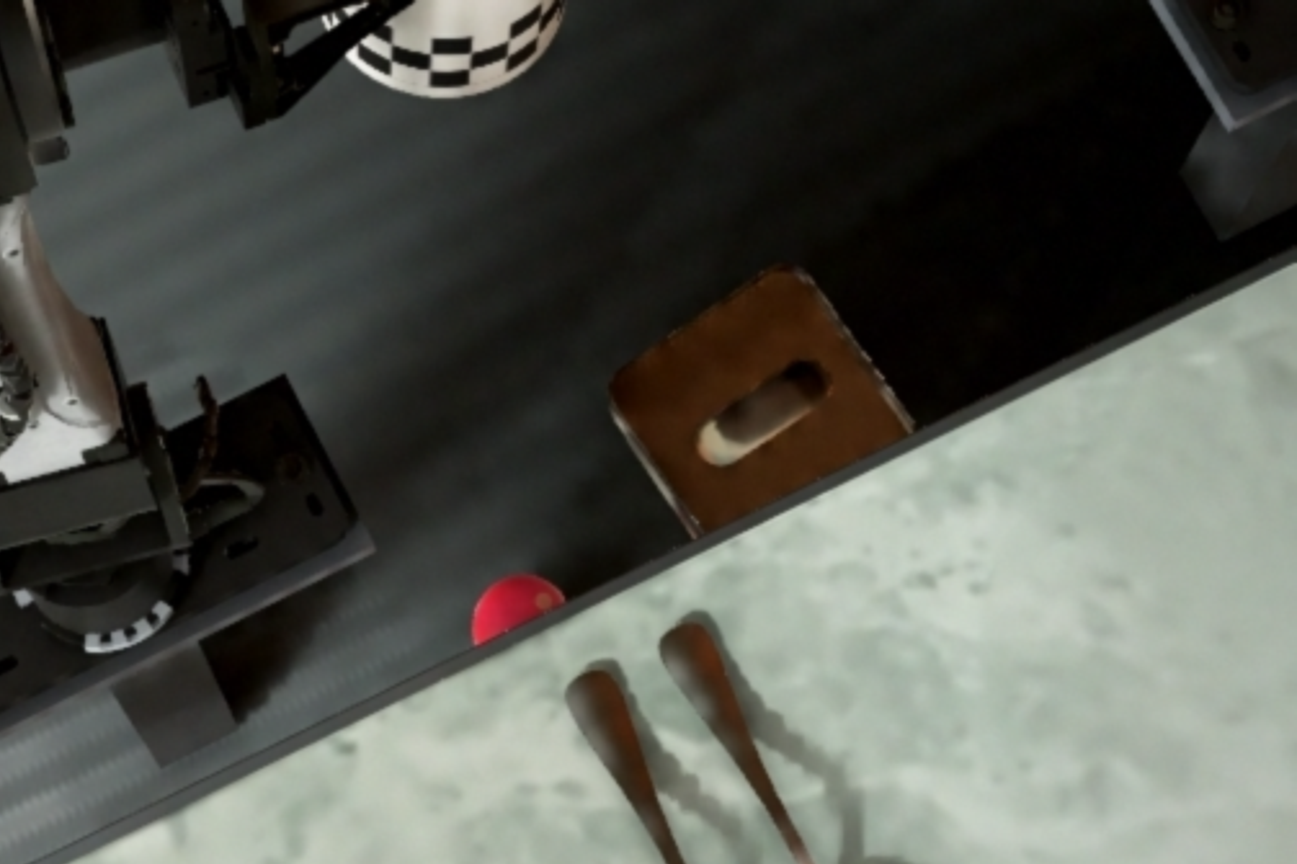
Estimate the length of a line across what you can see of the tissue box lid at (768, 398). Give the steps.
Actual size ≈ 12.4 cm
Opposite edges: (653, 477), (855, 339)
Size in pixels = √((855 − 653)² + (477 − 339)²) = 245 px
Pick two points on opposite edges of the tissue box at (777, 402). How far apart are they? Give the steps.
Actual size ≈ 7.5 cm
Opposite edges: (701, 453), (826, 371)
Size in pixels = √((826 − 701)² + (453 − 371)²) = 149 px
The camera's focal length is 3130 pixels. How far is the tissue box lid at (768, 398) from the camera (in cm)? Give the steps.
Distance from the camera = focal length × actual size / size in pixels = 3130 × 12.4 / 245 = 158.4 cm
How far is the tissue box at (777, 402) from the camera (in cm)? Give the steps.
Distance from the camera = focal length × actual size / size in pixels = 3130 × 7.5 / 149 = 157.6 cm
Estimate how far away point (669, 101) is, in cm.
168.5
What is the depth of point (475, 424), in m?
1.645
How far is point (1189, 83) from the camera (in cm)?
168.2
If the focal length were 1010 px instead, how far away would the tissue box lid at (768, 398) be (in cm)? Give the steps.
Distance from the camera = focal length × actual size / size in pixels = 1010 × 12.4 / 245 = 51.1 cm
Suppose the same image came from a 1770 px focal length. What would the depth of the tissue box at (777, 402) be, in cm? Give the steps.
Distance from the camera = focal length × actual size / size in pixels = 1770 × 7.5 / 149 = 89.1 cm
